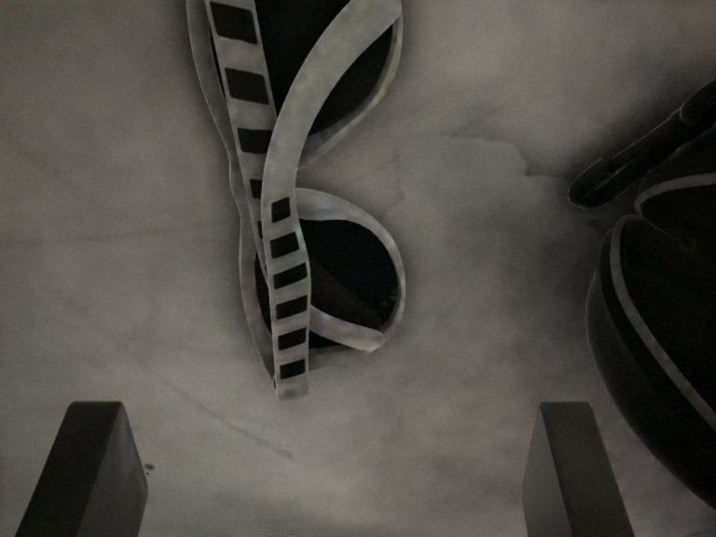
Operator: Work out how far left or right the spot at column 661, row 210 is from the claw.
Robot: Right: 8.1 centimeters
Operator: Work out how far left or right the white sunglasses at pixel column 284, row 116 is from the claw.
Robot: Left: 0.9 centimeters
Operator: Work out how far left or right the spot at column 539, row 40 is from the claw.
Robot: Right: 4.5 centimeters
Operator: Work out how far left or right the spot at column 198, row 341 is from the claw.
Robot: Left: 4.2 centimeters
